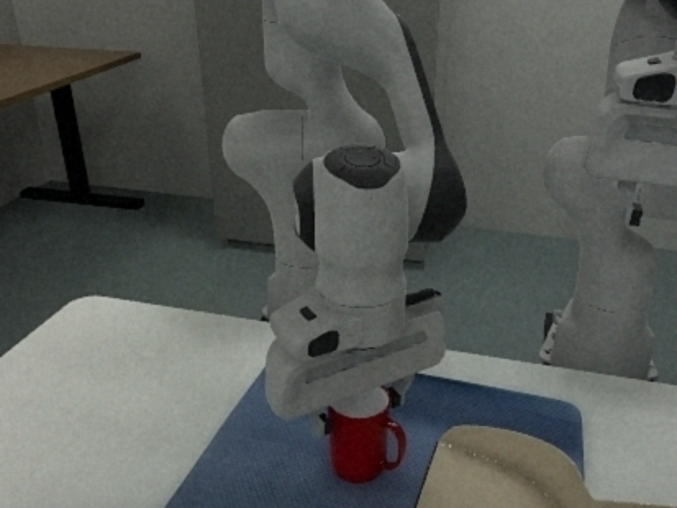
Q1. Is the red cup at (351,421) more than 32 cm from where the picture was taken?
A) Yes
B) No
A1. A) Yes

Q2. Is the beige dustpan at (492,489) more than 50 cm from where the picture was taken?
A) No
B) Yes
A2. B) Yes

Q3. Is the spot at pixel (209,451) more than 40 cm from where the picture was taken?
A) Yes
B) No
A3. A) Yes

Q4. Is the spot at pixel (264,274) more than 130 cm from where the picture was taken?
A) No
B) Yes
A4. B) Yes

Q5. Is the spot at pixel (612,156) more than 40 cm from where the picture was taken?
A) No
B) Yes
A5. B) Yes

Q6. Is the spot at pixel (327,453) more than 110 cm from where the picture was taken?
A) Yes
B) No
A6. B) No

